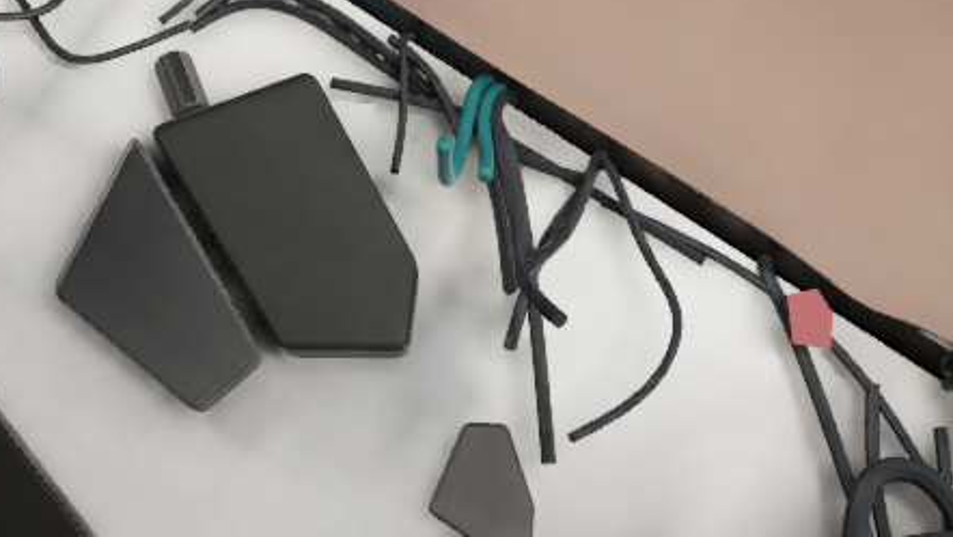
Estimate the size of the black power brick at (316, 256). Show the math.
Real size ≈ 10.8 cm
Edges: (230, 99), (372, 357)
Size in the image = √((372 − 230)² + (357 − 99)²) = 294 px
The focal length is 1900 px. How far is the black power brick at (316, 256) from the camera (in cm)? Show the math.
Depth = focal length × real size ÷ size in the image = 1900 × 10.8 ÷ 294 = 69.8 cm
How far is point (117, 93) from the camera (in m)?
0.72
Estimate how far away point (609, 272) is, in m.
0.71
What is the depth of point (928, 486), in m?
0.67
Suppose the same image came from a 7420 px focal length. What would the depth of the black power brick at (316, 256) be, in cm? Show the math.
Depth = focal length × real size ÷ size in the image = 7420 × 10.8 ÷ 294 = 272.6 cm
